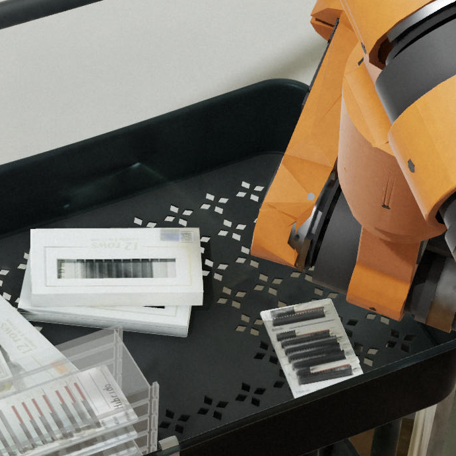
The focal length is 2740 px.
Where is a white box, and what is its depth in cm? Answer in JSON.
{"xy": [62, 279], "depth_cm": 186.0}
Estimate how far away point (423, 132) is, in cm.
99.7
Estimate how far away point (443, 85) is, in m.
0.989
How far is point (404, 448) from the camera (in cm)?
260.6
